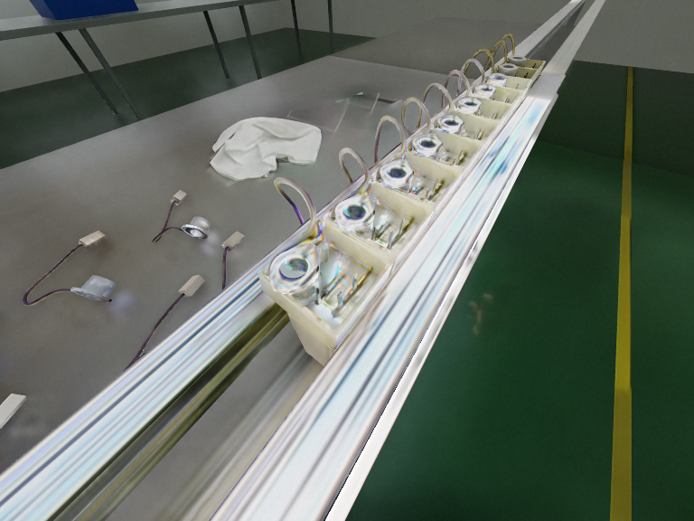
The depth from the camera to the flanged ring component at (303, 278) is 0.11 m.
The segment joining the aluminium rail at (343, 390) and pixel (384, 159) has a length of 0.19 m.
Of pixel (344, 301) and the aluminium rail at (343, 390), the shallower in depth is the aluminium rail at (343, 390).
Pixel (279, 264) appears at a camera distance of 0.11 m.
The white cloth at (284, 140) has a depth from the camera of 0.46 m.
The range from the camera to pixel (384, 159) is 0.21 m.
